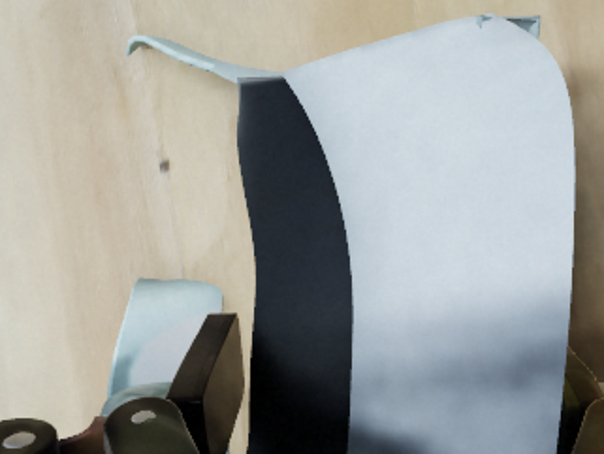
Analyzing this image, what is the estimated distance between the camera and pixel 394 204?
126mm

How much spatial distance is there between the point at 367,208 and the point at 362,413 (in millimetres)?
40

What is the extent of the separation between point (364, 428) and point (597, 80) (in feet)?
0.342

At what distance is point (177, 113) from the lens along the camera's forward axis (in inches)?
9.96

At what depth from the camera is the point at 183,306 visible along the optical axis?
9.11 inches

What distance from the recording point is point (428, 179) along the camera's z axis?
0.120m

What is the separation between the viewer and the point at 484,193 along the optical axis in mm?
109

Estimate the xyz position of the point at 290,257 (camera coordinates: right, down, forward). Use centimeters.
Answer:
(-0.2, 0.7, 14.3)

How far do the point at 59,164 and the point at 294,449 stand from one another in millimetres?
204

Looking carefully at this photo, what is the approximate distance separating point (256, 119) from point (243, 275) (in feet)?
0.273

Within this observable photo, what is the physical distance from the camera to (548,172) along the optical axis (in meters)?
0.102

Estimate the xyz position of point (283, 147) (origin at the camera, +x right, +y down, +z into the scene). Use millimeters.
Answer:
(-4, -18, 154)

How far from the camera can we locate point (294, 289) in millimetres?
140

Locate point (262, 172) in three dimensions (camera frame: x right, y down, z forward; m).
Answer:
(-0.009, -0.013, 0.160)

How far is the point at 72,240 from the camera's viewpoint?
0.293m

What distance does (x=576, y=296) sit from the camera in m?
0.164

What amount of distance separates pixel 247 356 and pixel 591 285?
0.121 metres
